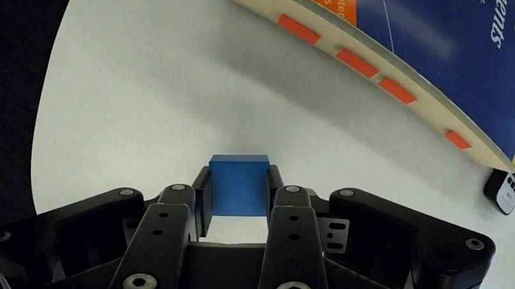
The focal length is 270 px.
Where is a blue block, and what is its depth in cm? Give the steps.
Location: (243, 195)
Endpoints: (238, 216), (239, 154)
Size in pixels = sqrt((239 - 238)^2 + (216 - 154)^2) = 62 px
Real size: about 3.1 cm
Distance from the camera = focal length * real size / size in pixels = 270 * 3.1 / 62 = 13.5 cm
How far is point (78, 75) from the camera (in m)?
0.164
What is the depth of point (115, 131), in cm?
16.9
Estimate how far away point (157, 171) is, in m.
0.172
